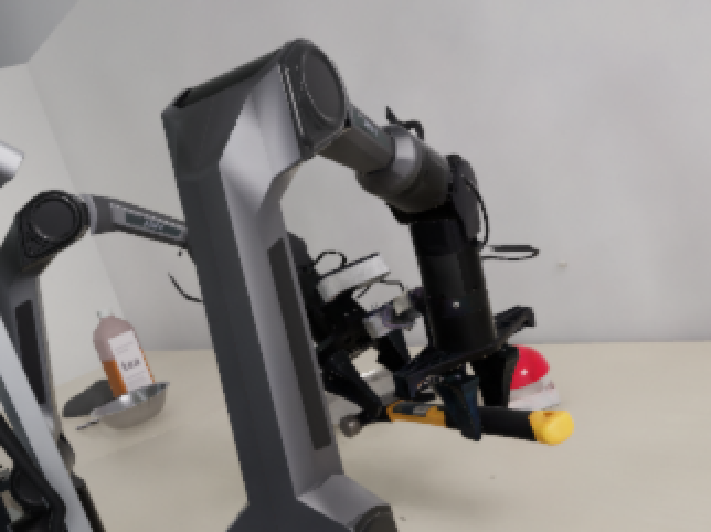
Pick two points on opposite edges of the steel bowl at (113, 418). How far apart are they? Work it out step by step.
True size ≈ 13.5 cm
Edges: (101, 421), (165, 395)
Apparent size = sqrt((165 - 101)^2 + (421 - 395)^2) = 69 px
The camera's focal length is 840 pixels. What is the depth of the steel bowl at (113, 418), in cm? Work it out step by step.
Depth = focal length * true size / apparent size = 840 * 13.5 / 69 = 164.3 cm
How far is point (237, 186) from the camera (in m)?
0.45
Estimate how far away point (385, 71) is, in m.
1.38
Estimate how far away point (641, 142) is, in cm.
105.5
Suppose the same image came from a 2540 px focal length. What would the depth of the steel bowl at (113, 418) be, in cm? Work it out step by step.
Depth = focal length * true size / apparent size = 2540 * 13.5 / 69 = 497.0 cm
